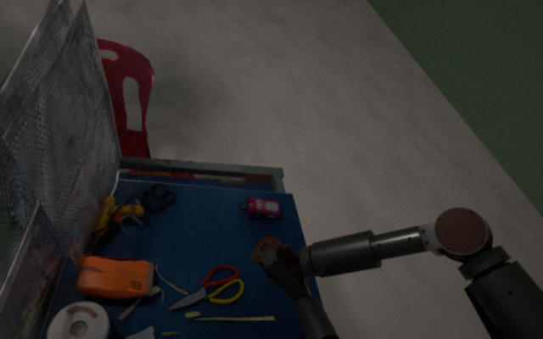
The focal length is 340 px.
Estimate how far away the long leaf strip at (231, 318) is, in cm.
88.2
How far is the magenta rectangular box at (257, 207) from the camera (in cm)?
113.3
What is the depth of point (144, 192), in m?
1.03
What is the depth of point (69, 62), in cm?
70.1
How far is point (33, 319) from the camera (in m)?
0.71
